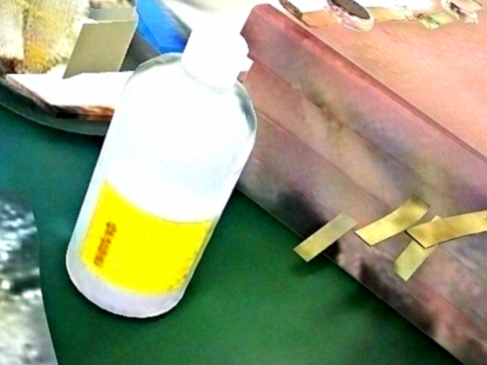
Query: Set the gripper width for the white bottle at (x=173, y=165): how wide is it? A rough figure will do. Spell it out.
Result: Seven centimetres.
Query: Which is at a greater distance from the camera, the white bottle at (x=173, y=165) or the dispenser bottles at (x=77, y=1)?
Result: The dispenser bottles.
